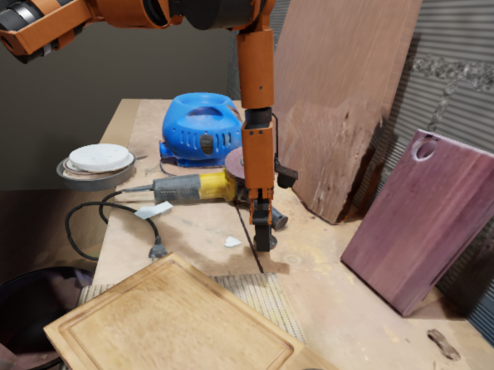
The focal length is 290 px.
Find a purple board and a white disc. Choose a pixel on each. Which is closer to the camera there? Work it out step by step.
Purple board: at (459, 180), depth ~ 38.2 cm
White disc: at (89, 160), depth ~ 73.0 cm
Compare the depths: 38.2 < 73.0
Answer: purple board
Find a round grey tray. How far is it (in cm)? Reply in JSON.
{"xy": [108, 185], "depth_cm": 72.0}
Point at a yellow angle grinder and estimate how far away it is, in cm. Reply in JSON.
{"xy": [234, 182], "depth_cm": 66.4}
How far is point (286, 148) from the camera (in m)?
0.79
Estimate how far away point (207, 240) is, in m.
0.58
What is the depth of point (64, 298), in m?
1.44
